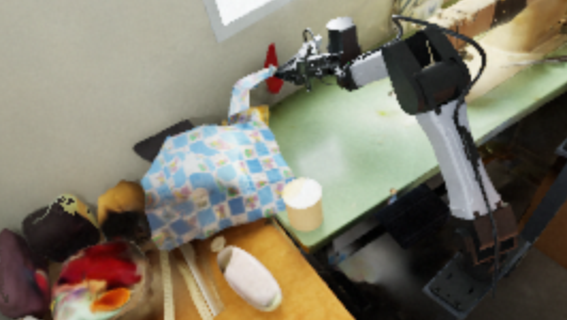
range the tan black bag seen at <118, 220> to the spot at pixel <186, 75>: 0.43 m.
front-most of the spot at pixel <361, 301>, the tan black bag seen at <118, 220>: The tan black bag seen at <118, 220>.
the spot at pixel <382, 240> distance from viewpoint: 1.60 m.
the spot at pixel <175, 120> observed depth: 1.00 m.
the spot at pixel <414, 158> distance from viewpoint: 0.93 m.
